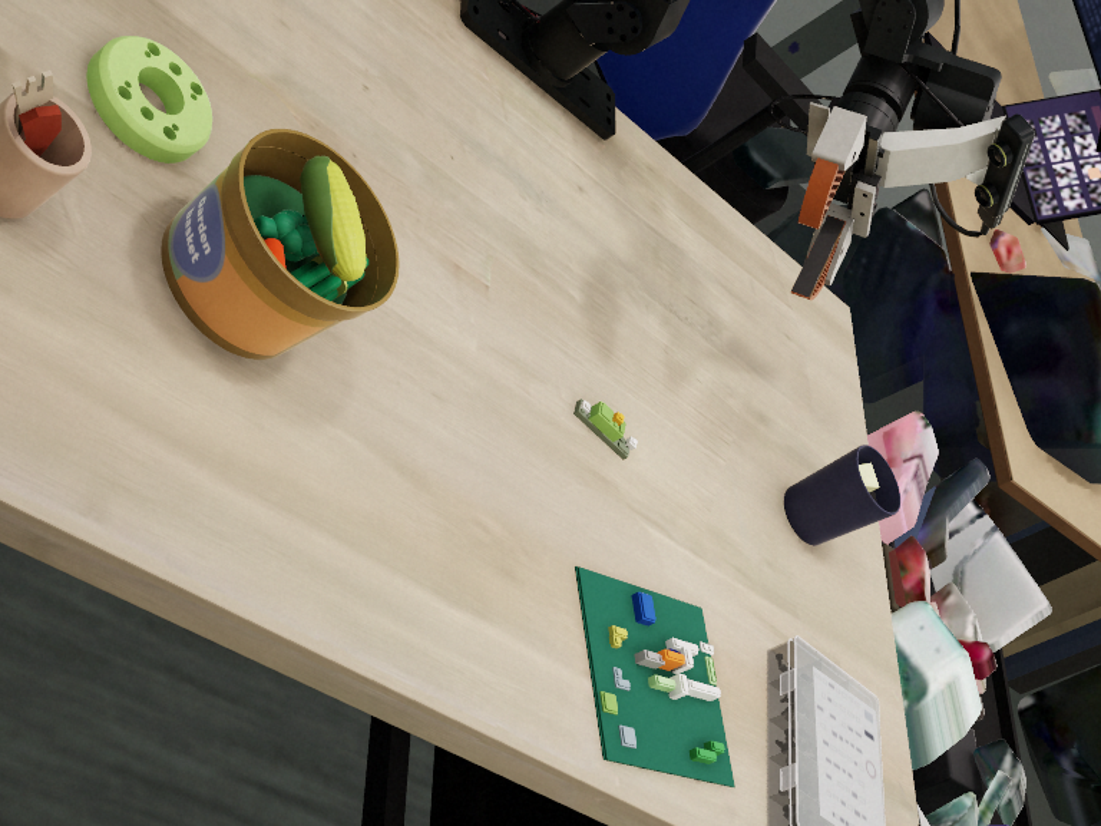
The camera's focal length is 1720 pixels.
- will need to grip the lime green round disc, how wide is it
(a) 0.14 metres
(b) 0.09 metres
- b
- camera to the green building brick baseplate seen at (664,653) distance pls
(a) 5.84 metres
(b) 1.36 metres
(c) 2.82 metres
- b
